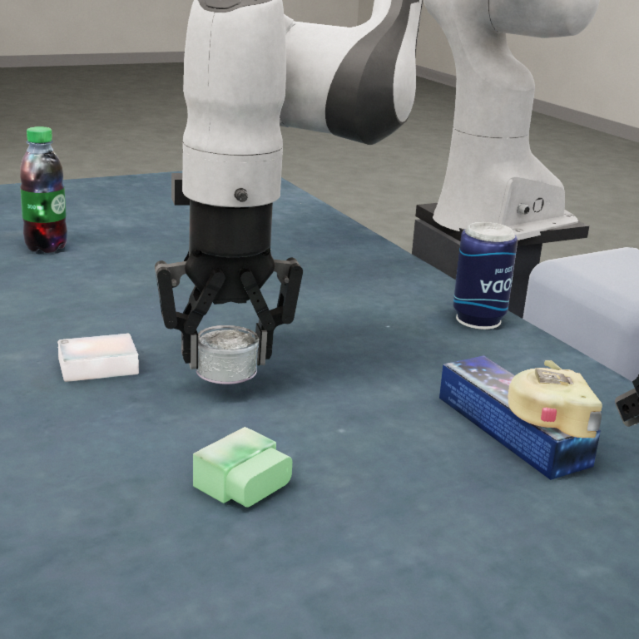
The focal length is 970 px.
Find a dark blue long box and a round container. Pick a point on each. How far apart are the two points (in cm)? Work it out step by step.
Dark blue long box: at (463, 379), depth ≈ 91.9 cm
Round container: at (225, 375), depth ≈ 91.2 cm
Difference across the image ≈ 22.5 cm
Depth difference = 91.9 − 91.2 = 0.7 cm
Straight-line distance = √(difference across the image² + depth difference²) = √(22.5² + 0.7²) = 22.5 cm
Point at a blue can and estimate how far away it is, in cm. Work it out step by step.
Position in the image: (481, 287)
Opposite edges: (477, 328), (491, 222)
Apparent span = √((491 − 477)² + (328 − 222)²) = 107 px
True span ≈ 12.5 cm
Depth = focal length × true span ÷ apparent span = 970 × 12.5 ÷ 107 = 113.3 cm
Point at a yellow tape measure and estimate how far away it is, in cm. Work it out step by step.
Position in the image: (561, 391)
Opposite edges: (510, 382), (601, 410)
Apparent span = √((601 − 510)² + (410 − 382)²) = 95 px
True span ≈ 8.1 cm
Depth = focal length × true span ÷ apparent span = 970 × 8.1 ÷ 95 = 82.7 cm
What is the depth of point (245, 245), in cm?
85.9
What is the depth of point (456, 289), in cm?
112.6
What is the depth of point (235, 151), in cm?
81.6
